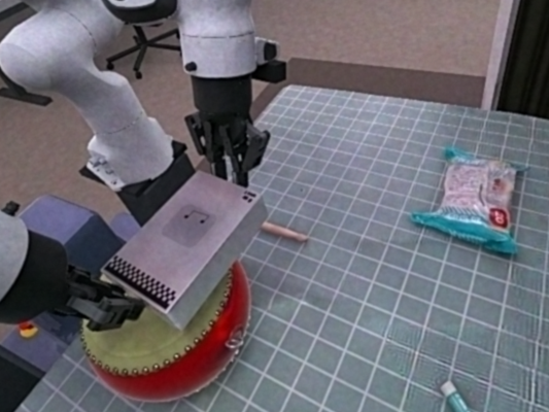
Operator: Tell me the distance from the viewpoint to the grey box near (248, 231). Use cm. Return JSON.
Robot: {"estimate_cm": 52.5}
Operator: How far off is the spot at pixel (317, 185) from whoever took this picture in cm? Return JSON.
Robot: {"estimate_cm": 81.0}
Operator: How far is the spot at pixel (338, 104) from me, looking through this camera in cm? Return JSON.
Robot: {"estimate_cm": 96.7}
